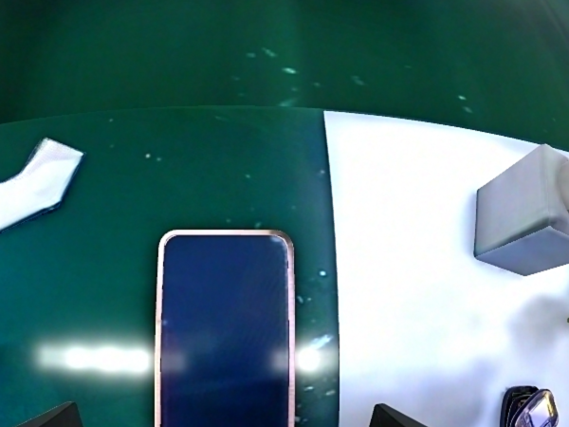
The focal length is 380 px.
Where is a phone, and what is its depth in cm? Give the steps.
Pixel: (218, 347)
Endpoints: (154, 365), (294, 365)
Size in pixels = 294 - 154 = 140 px
Real size: about 7.8 cm
Depth = focal length * real size / size in pixels = 380 * 7.8 / 140 = 21.2 cm
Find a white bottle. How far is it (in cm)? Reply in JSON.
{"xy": [511, 207], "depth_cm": 18.2}
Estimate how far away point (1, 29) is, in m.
0.280
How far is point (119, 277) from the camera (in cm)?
22.3
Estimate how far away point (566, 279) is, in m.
0.217
